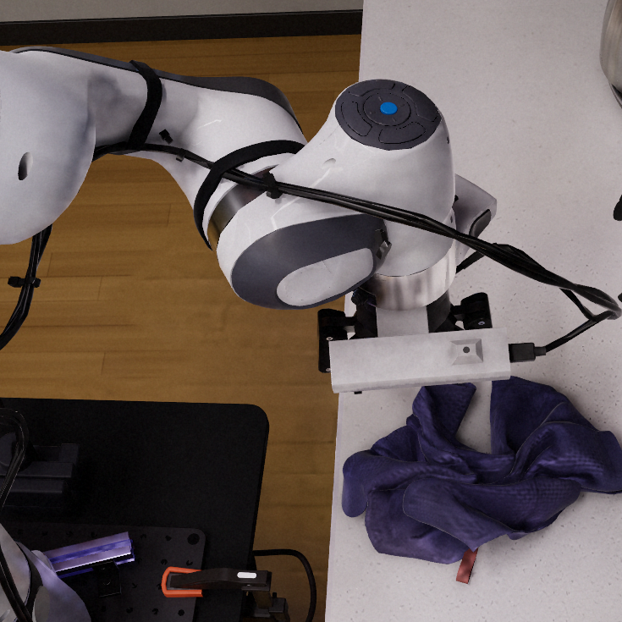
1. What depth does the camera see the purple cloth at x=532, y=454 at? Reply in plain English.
The camera is 1.18 m from the purple cloth at x=532, y=454.
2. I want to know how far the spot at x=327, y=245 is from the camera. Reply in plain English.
Looks like 0.87 m.
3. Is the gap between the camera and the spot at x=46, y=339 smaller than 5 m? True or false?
True.
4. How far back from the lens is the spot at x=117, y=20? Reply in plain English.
It's 2.81 m away.
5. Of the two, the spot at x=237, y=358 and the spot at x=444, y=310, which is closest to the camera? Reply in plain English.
The nearer one is the spot at x=444, y=310.
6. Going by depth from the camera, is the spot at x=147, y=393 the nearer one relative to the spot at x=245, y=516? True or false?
False.
